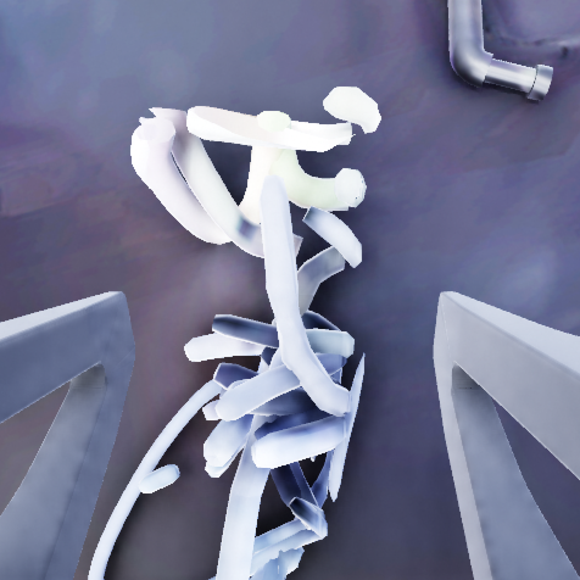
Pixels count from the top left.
Estimate depth: the surface at column 159, row 57. Report lengths in centimetres. Answer in a sentence. -> Seen from the camera, the surface at column 159, row 57 lies at a depth of 22.2 cm.
need distance the surface at column 469, row 81 to the surface at column 111, row 316
Report lengths in centimetres. Answer in a sentence. -> From the surface at column 469, row 81 to the surface at column 111, row 316 it is 16.3 cm.
I need the actual distance from the surface at column 201, row 224 to the surface at column 325, row 65, not the on-screen one. Report lengths in centimetres. Answer in a sentence. -> From the surface at column 201, row 224 to the surface at column 325, row 65 it is 8.3 cm.
